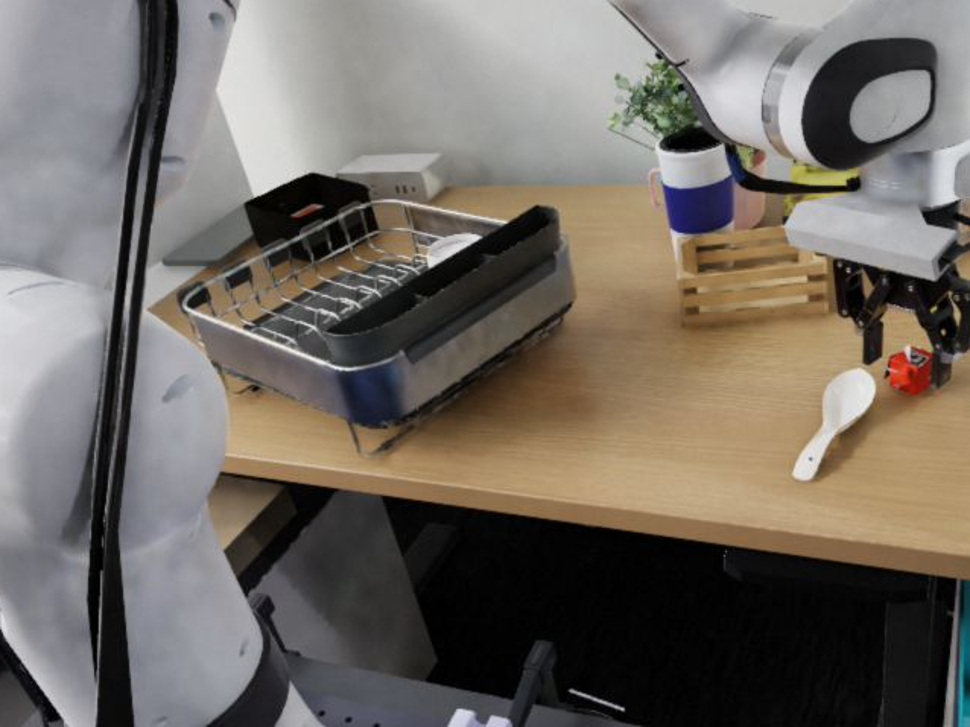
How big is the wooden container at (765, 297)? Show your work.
Actual size: about 15.7 cm
Opposite edges: (676, 281), (826, 267)
Size in pixels = sqrt((826 - 676)^2 + (281 - 267)^2) = 151 px
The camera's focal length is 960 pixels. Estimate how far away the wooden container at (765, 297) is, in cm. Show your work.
Depth = focal length * actual size / size in pixels = 960 * 15.7 / 151 = 99.8 cm
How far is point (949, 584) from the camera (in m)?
1.687
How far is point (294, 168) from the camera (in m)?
1.788
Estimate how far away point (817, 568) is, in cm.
77.9
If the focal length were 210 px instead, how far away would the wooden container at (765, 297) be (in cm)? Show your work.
Depth = focal length * actual size / size in pixels = 210 * 15.7 / 151 = 21.8 cm
